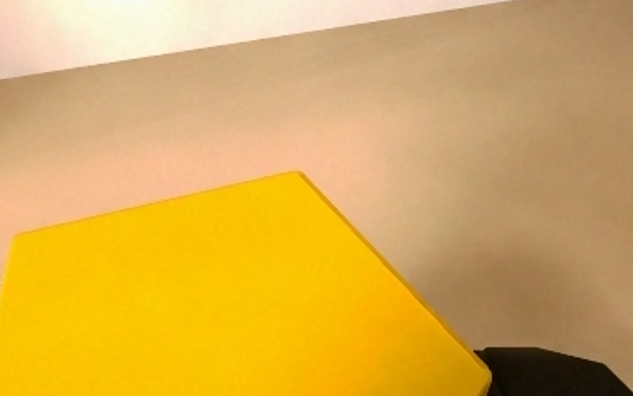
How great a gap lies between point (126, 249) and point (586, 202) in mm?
130

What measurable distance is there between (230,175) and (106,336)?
120 millimetres

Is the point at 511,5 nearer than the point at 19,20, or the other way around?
the point at 19,20

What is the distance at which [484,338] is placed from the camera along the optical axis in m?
0.167

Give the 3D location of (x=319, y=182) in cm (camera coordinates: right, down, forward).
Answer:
(0.1, -0.3, 19.0)

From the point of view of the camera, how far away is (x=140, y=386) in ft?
0.227

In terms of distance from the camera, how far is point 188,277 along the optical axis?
0.247ft

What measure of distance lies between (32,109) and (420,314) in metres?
0.148

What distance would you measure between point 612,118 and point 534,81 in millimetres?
18

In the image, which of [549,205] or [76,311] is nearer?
[76,311]

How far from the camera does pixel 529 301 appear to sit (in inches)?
6.78

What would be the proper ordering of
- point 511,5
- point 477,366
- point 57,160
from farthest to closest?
point 511,5
point 57,160
point 477,366

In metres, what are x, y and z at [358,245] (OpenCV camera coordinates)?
(0.003, 0.004, 0.078)

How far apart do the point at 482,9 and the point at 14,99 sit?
10.8 cm

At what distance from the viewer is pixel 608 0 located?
231 mm

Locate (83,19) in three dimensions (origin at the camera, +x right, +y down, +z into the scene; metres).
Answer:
(-0.049, -0.038, 0.202)

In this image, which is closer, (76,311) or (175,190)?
(76,311)

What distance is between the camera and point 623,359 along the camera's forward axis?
164mm

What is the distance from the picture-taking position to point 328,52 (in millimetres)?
216

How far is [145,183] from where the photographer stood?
0.619 ft

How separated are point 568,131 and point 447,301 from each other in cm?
5.2

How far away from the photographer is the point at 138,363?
0.231 feet

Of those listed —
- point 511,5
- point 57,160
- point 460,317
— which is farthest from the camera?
point 511,5
